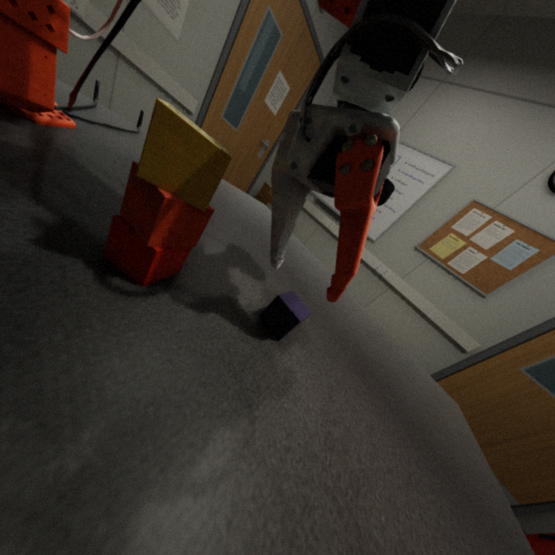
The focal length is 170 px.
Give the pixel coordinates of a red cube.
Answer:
[142,266]

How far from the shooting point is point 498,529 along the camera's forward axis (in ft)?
0.474

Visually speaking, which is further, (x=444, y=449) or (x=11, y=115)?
(x=444, y=449)

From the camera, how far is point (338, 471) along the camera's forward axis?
0.095m

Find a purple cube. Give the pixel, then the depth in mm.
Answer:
(276, 316), 140 mm

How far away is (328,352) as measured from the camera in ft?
0.584

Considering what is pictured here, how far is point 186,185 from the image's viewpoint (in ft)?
0.257

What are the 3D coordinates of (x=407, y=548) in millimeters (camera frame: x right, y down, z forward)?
(70, 146, 89)

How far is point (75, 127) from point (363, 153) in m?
0.305

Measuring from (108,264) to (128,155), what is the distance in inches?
8.55

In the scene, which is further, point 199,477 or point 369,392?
point 369,392

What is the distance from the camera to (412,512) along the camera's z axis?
0.345 ft

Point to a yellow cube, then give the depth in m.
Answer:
[189,173], 0.076 m

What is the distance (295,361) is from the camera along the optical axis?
13.7cm

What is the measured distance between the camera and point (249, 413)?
8.8cm

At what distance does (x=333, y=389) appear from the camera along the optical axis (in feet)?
0.465

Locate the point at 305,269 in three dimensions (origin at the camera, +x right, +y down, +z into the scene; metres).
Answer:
(0.060, -0.018, 0.354)

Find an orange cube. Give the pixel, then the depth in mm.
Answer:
[170,217], 84 mm

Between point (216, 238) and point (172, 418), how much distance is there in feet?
0.576

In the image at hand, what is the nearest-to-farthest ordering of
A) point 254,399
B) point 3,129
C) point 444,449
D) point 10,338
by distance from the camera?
point 10,338
point 254,399
point 3,129
point 444,449
